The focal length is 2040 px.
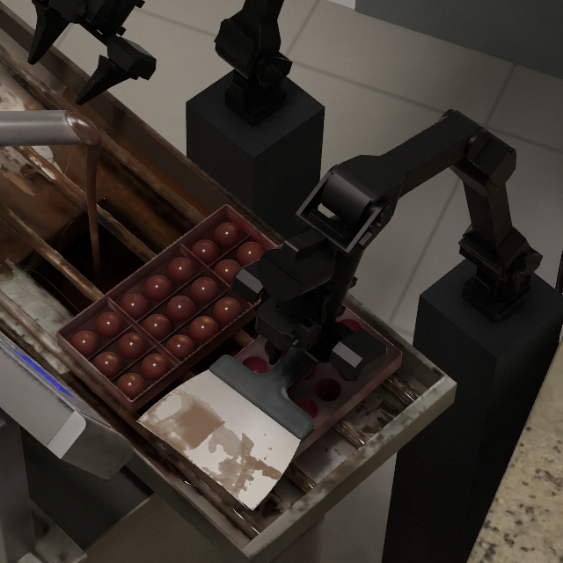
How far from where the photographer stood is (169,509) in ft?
7.949

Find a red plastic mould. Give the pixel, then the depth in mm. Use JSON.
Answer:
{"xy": [164, 321], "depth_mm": 2390}

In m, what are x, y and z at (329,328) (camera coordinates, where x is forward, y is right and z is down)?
(2.235, 0.053, 0.052)

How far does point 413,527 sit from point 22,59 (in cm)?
97.0

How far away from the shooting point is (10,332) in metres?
2.379

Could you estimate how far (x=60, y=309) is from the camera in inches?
97.21

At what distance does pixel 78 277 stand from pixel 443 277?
535 mm

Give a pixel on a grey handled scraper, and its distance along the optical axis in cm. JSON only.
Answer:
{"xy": [239, 417], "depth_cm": 227.6}

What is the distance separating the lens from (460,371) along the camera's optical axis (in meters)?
2.736

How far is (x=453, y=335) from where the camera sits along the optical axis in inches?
106.09

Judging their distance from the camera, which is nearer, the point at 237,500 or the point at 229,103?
the point at 237,500

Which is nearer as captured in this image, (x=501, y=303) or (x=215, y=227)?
(x=215, y=227)

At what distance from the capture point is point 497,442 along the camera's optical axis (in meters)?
2.862

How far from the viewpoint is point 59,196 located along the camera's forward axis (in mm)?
2565

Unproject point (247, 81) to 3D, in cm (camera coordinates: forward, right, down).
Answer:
(280.7, -4.7, -27.6)

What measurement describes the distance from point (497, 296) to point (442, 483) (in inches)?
16.55

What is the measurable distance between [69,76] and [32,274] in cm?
26.1

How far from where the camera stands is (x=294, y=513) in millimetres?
2249

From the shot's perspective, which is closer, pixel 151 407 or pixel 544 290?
pixel 151 407
